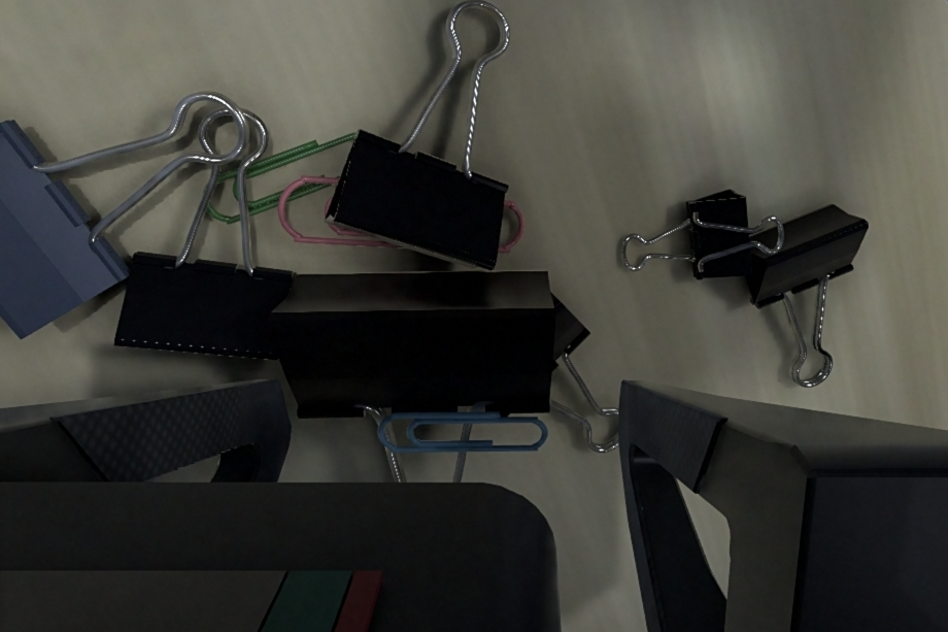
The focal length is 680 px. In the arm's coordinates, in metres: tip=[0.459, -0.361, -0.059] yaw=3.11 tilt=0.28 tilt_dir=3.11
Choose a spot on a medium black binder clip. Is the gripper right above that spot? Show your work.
Medium black binder clip: at (236, 303)
Going straight down, the gripper lands at: (446, 395)
Error right in the image ≈ -0.039 m
Error up in the image ≈ 0.021 m
Image right, in the arm's axes = (cos(yaw), sin(yaw)) = (cos(3.11), sin(3.11)) = (-1.000, 0.032)
Image up, in the arm's axes = (-sin(yaw), cos(yaw)) = (-0.032, -1.000)
Move = error right × image right + error up × image up = -0.039 × (-1.000, 0.032) + 0.021 × (-0.032, -1.000) = (0.038, -0.022) m
Goal = tip + move = (0.459, -0.361) + (0.038, -0.022) = (0.497, -0.383) m
Distance to move = √(0.038² + (-0.022)²) = 0.044 m
Lined up (within 0.02 m)? 0.044 ≥ 0.02, so no
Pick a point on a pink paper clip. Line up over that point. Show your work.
Pink paper clip: at (342, 241)
Going straight down, the gripper lands at: (446, 395)
Error right in the image ≈ -0.019 m
Error up in the image ≈ 0.029 m
Image right, in the arm's axes = (cos(yaw), sin(yaw)) = (cos(3.11), sin(3.11)) = (-1.000, 0.032)
Image up, in the arm's axes = (-sin(yaw), cos(yaw)) = (-0.032, -1.000)
Move = error right × image right + error up × image up = -0.019 × (-1.000, 0.032) + 0.029 × (-0.032, -1.000) = (0.018, -0.030) m
Goal = tip + move = (0.459, -0.361) + (0.018, -0.030) = (0.477, -0.391) m
Distance to move = √(0.018² + (-0.030)²) = 0.035 m
Lined up to begin with (within 0.02 m)? 0.035 ≥ 0.02, so no
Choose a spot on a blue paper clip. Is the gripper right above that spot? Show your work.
Blue paper clip: at (458, 418)
Going straight down, the gripper lands at: (446, 395)
Error right in the image ≈ 0.001 m
Error up in the image ≈ -0.004 m
Image right, in the arm's axes = (cos(yaw), sin(yaw)) = (cos(3.11), sin(3.11)) = (-1.000, 0.032)
Image up, in the arm's axes = (-sin(yaw), cos(yaw)) = (-0.032, -1.000)
Move = error right × image right + error up × image up = 0.001 × (-1.000, 0.032) + (-0.004) × (-0.032, -1.000) = (-0.001, 0.004) m
Goal = tip + move = (0.459, -0.361) + (-0.001, 0.004) = (0.458, -0.357) m
Distance to move = √((-0.001)² + 0.004²) = 0.004 m
Lined up (within 0.02 m)? 0.004 < 0.02, so yes
